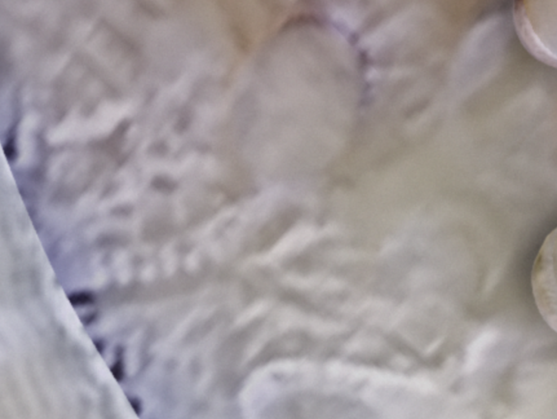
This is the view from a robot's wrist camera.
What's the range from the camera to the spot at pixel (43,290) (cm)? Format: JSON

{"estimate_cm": 18.9}

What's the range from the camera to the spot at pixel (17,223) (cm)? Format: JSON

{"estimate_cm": 18.6}

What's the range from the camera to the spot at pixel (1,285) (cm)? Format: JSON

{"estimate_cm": 19.0}

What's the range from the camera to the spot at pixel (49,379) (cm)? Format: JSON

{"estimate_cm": 19.1}

